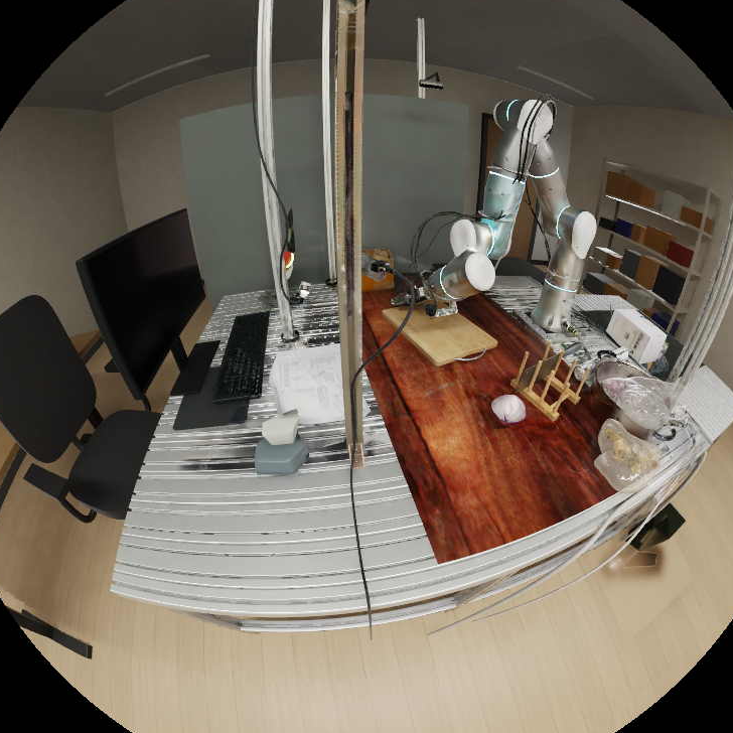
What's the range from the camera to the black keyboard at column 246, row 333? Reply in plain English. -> 36.2in from the camera.
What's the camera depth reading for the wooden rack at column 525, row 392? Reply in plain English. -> Around 26.9in.
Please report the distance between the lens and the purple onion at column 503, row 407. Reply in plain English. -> Estimated at 24.1in.
